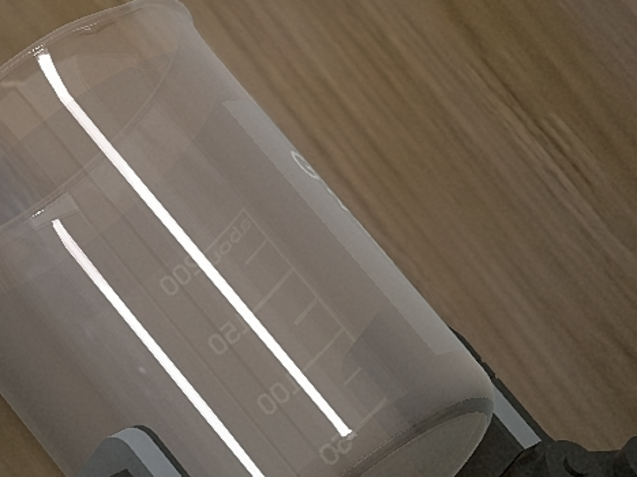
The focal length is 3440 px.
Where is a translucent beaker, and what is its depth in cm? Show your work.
Pixel: (247, 289)
Edge pixels: (31, 431), (328, 188)
Apparent span = √((328 − 31)² + (431 − 188)²) = 384 px
Actual span ≈ 6.8 cm
Depth = focal length × actual span / apparent span = 3440 × 6.8 / 384 = 60.9 cm
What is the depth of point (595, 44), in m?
1.032
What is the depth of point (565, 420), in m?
0.920
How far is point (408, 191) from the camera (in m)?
0.951
